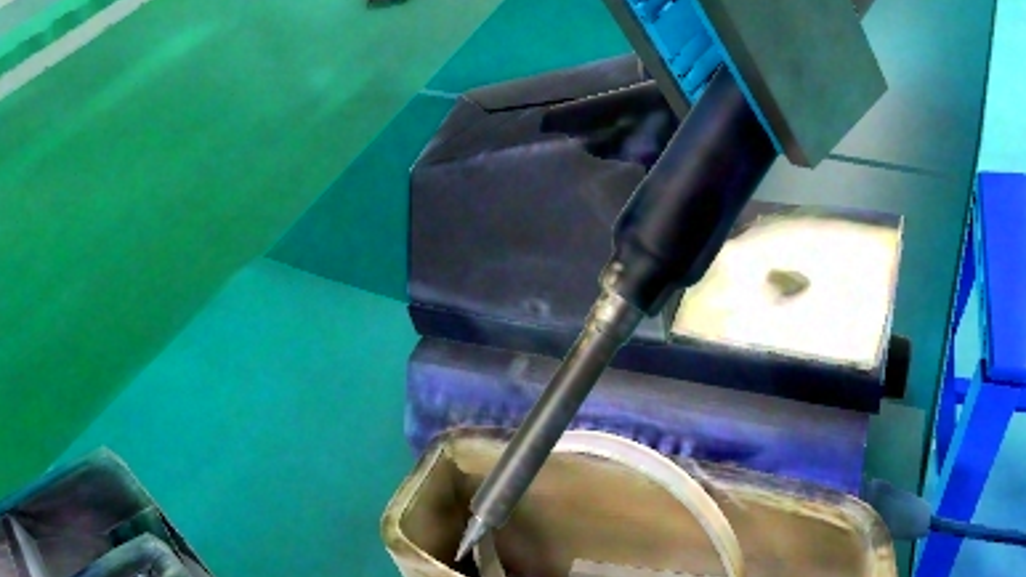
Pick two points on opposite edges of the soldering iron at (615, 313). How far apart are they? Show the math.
Real size: about 9.7 cm
Edges: (457, 551), (751, 110)
Size in pixels = sqrt((751 - 457)^2 + (551 - 110)^2) = 530 px
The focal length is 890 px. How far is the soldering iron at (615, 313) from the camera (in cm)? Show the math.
Depth = focal length * real size / size in pixels = 890 * 9.7 / 530 = 16.3 cm
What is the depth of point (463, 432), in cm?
27.1
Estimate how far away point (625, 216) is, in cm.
16.5
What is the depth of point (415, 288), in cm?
28.1
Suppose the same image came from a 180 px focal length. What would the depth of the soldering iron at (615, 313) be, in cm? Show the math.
Depth = focal length * real size / size in pixels = 180 * 9.7 / 530 = 3.3 cm
